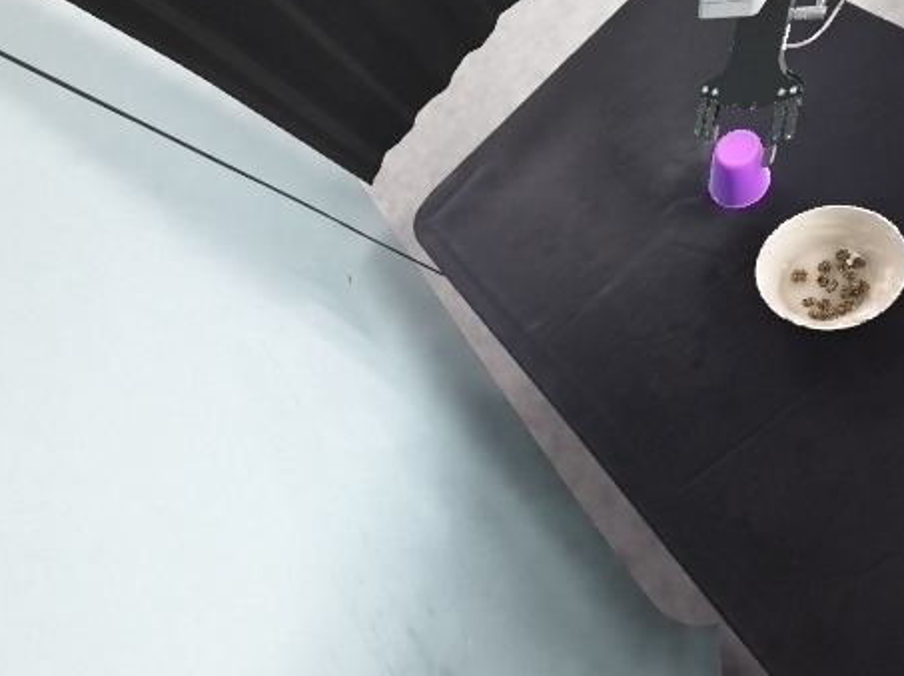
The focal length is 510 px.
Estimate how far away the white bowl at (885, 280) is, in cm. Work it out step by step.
Actual size ≈ 13.0 cm
Edges: (833, 205), (833, 328)
Size in pixels = 328 − 205 = 123 px
Depth = focal length × actual size ÷ size in pixels = 510 × 13.0 ÷ 123 = 53.9 cm
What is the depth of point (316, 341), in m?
0.949
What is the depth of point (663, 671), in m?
1.031
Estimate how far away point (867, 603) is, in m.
0.536
